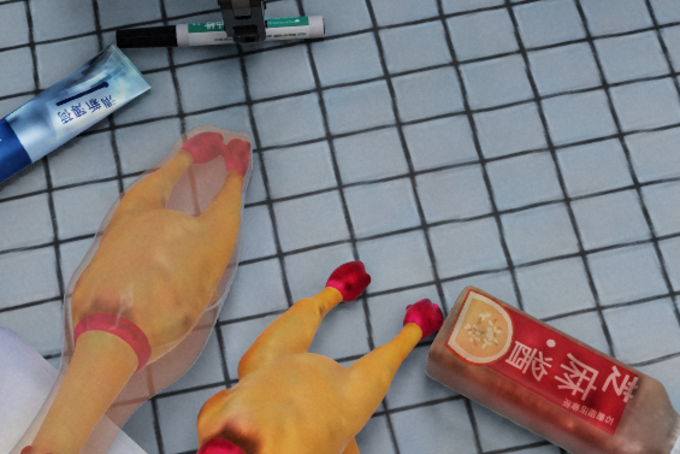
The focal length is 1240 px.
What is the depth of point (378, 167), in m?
0.818
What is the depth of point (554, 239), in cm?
79.6
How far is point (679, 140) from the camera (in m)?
0.821
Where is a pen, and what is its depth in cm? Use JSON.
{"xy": [281, 29], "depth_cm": 84.4}
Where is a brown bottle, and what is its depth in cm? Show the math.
Pixel: (538, 354)
Opposite edges: (441, 325), (672, 447)
Span in the image = √((672 − 441)² + (447 − 325)²) = 261 px
Physical span ≈ 14.6 cm
Depth = focal length × physical span ÷ span in the image = 1240 × 14.6 ÷ 261 = 69.4 cm
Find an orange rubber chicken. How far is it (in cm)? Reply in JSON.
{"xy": [294, 436], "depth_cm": 65.1}
